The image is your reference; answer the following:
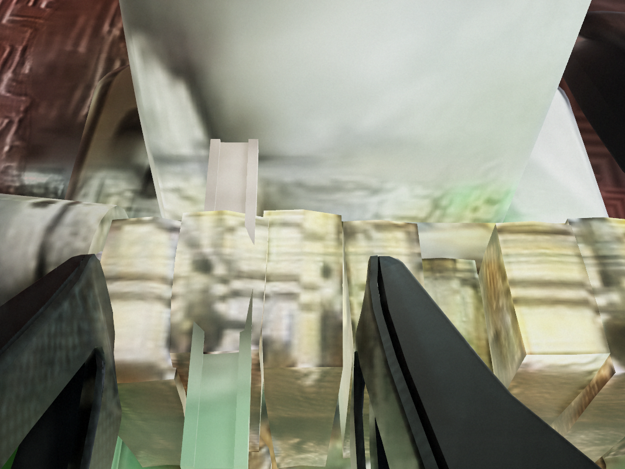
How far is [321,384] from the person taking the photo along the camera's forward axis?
99 millimetres

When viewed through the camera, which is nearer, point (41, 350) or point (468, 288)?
point (41, 350)

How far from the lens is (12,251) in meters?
0.107

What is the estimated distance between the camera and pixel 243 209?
11.0 centimetres

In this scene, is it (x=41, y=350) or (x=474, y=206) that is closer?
(x=41, y=350)

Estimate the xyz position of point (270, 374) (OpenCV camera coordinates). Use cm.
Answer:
(-0.6, 1.9, 9.6)

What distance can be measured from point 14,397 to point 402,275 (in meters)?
0.044

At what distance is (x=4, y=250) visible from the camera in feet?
0.352

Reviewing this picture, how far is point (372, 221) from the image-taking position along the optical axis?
0.109 m

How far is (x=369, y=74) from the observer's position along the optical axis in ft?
0.550

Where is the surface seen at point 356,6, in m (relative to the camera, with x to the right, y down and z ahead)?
(0.010, -0.050, 0.153)

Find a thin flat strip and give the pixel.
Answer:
[209, 438]

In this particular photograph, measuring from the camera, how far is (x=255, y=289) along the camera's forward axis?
10.0cm

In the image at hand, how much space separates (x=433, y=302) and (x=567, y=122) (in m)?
0.215

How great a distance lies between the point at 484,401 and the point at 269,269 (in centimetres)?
5.2

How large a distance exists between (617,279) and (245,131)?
10.4 centimetres

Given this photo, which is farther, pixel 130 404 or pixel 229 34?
pixel 229 34

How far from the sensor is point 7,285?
0.348 ft
